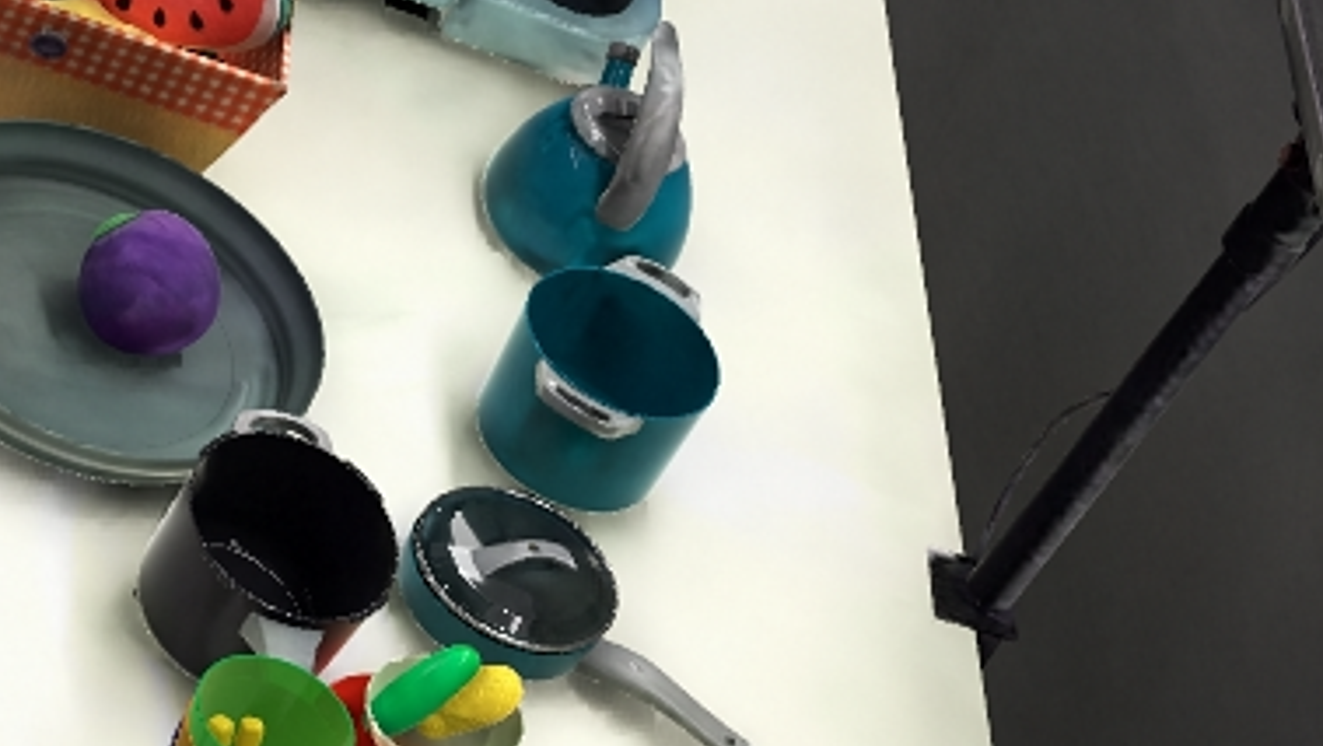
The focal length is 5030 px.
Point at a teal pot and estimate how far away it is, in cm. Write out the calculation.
Position in the image: (554, 401)
Edges: (514, 324), (685, 438)
Size in the image = √((685 - 514)² + (438 - 324)²) = 206 px
Physical size ≈ 10.9 cm
Distance from the camera = focal length × physical size / size in the image = 5030 × 10.9 / 206 = 266.2 cm
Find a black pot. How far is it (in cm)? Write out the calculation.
Position in the image: (299, 534)
Edges: (166, 654), (355, 465)
Size in the image = √((355 - 166)² + (654 - 465)²) = 267 px
Physical size ≈ 13.5 cm
Distance from the camera = focal length × physical size / size in the image = 5030 × 13.5 / 267 = 254.3 cm
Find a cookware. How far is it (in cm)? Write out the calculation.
Position in the image: (565, 600)
Edges: (420, 521), (615, 618)
Size in the image = √((615 - 420)² + (618 - 521)²) = 218 px
Physical size ≈ 11.3 cm
Distance from the camera = focal length × physical size / size in the image = 5030 × 11.3 / 218 = 260.7 cm
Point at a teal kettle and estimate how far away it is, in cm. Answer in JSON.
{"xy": [593, 201], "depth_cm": 279.4}
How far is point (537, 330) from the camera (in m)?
2.727
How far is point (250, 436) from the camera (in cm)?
248.9
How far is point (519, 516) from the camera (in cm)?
261.0
